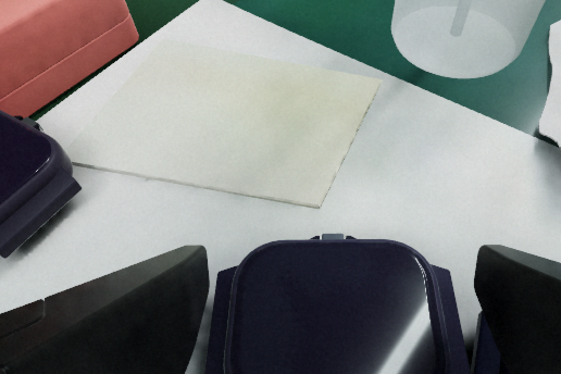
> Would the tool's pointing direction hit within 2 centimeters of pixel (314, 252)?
Yes
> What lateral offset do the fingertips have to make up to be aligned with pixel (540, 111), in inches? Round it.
right 3
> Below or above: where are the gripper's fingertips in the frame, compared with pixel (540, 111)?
Below
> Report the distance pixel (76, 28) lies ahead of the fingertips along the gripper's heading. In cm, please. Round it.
11
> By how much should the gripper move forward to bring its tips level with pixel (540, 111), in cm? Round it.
8
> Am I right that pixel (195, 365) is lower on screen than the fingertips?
Yes
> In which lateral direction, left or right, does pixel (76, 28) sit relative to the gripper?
left
